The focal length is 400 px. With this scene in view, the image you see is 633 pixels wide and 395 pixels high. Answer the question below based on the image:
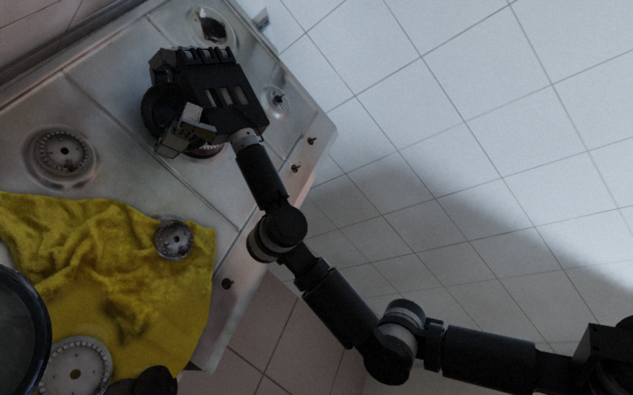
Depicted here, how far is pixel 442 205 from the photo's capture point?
123.2 centimetres

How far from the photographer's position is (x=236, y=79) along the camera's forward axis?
25.62 inches

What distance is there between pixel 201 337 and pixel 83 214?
0.280 metres

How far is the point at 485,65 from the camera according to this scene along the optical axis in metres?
0.898

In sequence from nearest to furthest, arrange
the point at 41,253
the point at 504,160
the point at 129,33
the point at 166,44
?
the point at 41,253 → the point at 129,33 → the point at 166,44 → the point at 504,160

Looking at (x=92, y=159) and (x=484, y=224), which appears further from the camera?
(x=484, y=224)

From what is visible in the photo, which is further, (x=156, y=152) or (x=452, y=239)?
(x=452, y=239)

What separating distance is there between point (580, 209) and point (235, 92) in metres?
0.959

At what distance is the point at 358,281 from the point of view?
5.552ft

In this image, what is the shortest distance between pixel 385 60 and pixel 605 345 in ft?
2.414

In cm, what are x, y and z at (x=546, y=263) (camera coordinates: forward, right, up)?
(124.7, 71.6, -20.6)

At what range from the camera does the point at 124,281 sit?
62.8 cm

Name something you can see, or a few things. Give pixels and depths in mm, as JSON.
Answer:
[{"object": "yellow cloth", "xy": [59, 246], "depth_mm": 564}]

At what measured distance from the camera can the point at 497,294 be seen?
4.699 feet

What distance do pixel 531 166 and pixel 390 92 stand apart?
41.0 cm

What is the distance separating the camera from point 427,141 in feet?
3.582

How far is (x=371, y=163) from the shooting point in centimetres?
121.6

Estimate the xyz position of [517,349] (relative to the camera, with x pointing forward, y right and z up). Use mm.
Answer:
(583, 292, -221)
